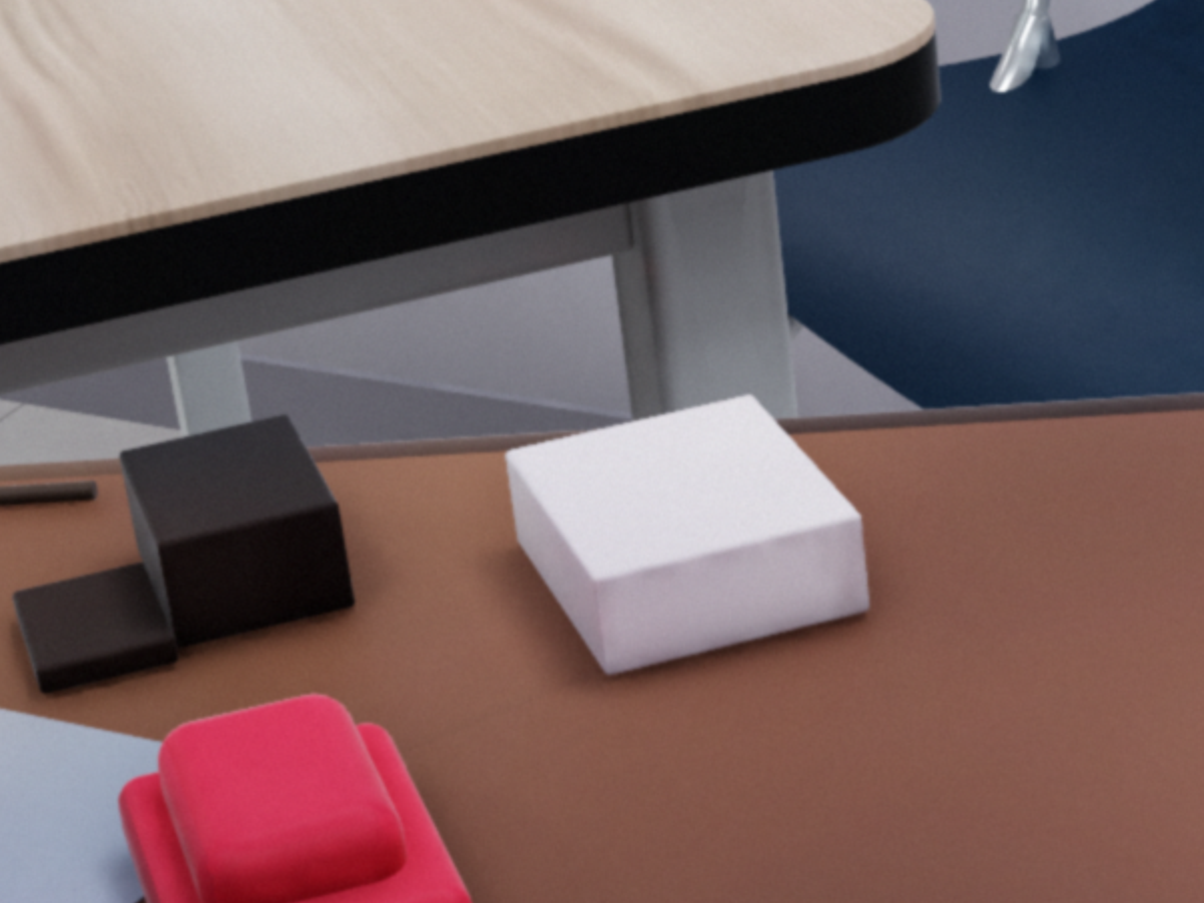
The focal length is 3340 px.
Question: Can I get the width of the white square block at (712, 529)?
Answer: 5.5 cm

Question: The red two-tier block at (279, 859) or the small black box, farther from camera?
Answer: the small black box

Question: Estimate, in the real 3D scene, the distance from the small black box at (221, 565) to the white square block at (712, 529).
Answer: 8.4 cm

